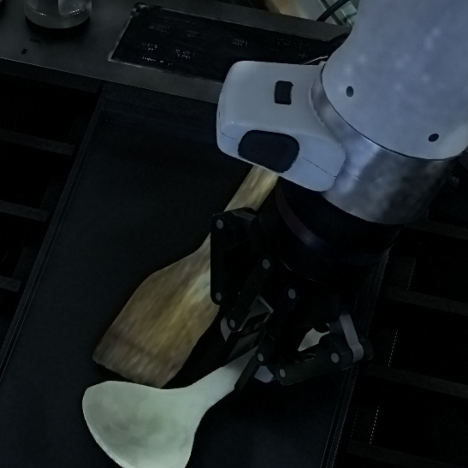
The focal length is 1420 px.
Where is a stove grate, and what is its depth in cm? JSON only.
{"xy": [434, 231], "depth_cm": 96.8}
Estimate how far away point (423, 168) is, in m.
0.74
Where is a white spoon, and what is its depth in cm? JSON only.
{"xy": [145, 447], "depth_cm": 91.0}
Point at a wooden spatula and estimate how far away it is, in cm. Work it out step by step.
Pixel: (158, 340)
Opposite edges: (138, 287), (203, 333)
Size in the image = sqrt((203 - 138)**2 + (333 - 287)**2) = 80 px
Physical size ~ 5.6 cm
Depth = focal length * physical size / size in the image = 1420 * 5.6 / 80 = 99.4 cm
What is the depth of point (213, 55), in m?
1.09
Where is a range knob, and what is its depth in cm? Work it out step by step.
Pixel: (46, 11)
Opposite edges: (24, 3), (91, 3)
Size in the image = 91 - 24 = 67 px
Physical size ~ 5.2 cm
Depth = focal length * physical size / size in the image = 1420 * 5.2 / 67 = 110.2 cm
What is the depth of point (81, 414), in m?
0.93
